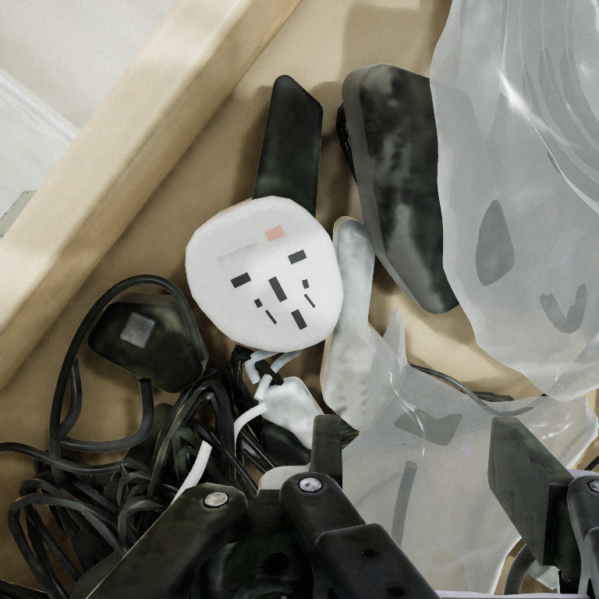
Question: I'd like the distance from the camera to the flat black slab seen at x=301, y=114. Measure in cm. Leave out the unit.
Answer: 20.6

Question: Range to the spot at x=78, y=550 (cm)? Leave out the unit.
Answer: 25.4

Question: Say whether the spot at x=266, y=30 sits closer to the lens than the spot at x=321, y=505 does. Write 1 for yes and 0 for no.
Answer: 0

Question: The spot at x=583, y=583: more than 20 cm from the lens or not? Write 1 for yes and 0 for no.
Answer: 0

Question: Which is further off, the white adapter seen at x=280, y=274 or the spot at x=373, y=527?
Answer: white adapter seen at x=280, y=274

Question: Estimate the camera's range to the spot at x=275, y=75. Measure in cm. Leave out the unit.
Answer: 23.4

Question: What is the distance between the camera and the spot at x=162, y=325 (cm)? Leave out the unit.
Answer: 22.8

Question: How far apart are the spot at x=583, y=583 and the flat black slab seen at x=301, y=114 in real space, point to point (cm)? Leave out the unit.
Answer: 16.2

